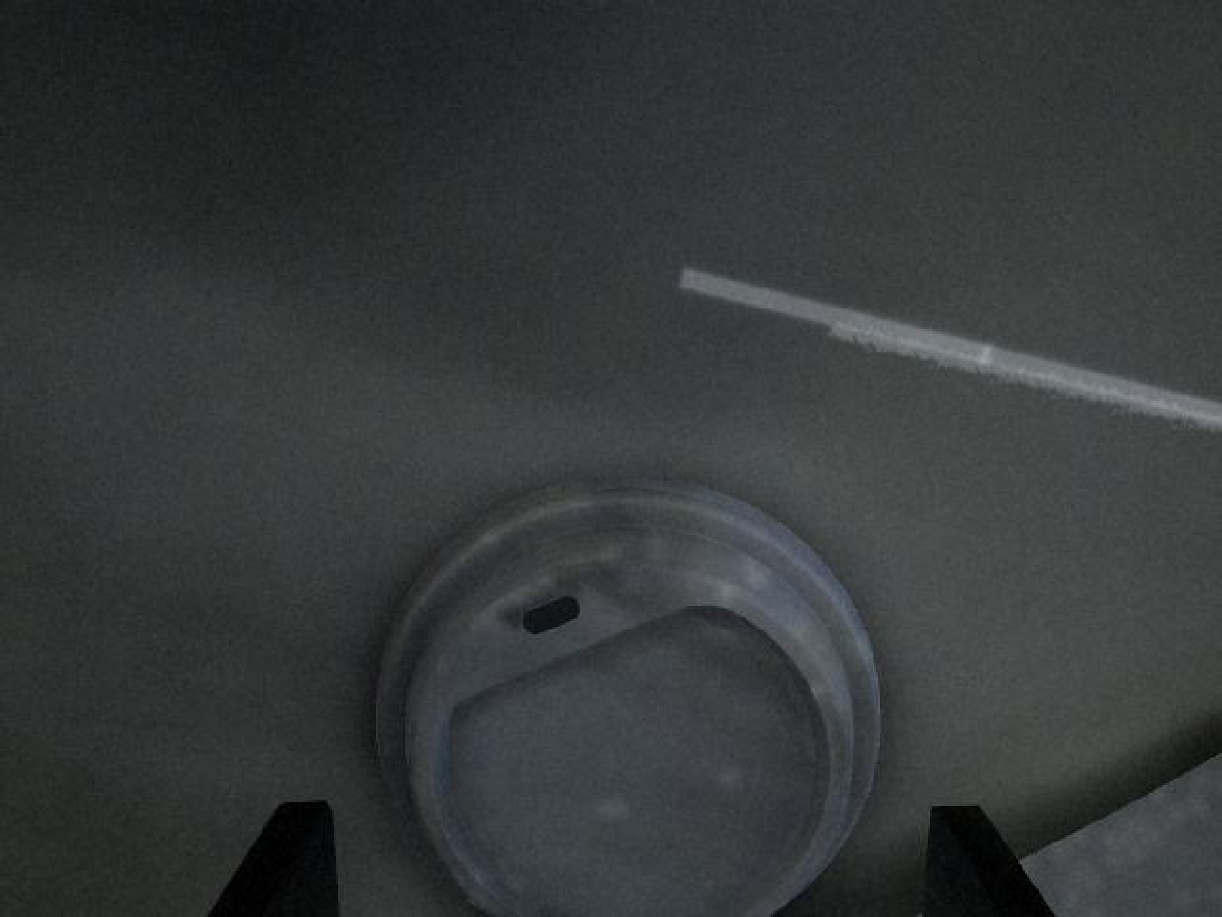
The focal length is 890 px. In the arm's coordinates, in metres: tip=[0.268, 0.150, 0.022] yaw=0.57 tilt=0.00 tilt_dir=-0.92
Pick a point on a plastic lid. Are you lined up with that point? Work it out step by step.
Plastic lid: pixel (697, 698)
Where the gripper would land: (621, 769)
Error right in the picture ≈ 0.013 m
Error up in the picture ≈ 0.013 m
Picture right, in the arm's axes = (cos(yaw), sin(yaw)) = (cos(0.57), sin(0.57)) = (0.842, 0.540)
Picture up, in the arm's axes = (-sin(yaw), cos(yaw)) = (-0.540, 0.842)
Move = error right × picture right + error up × picture up = 0.013 × (0.842, 0.540) + 0.013 × (-0.540, 0.842) = (0.004, 0.018) m
Target = tip + move = (0.268, 0.150) + (0.004, 0.018) = (0.272, 0.168) m
Distance to move = √(0.004² + 0.018²) = 0.018 m
Lined up (within 0.02 m)? 0.018 < 0.02, so yes
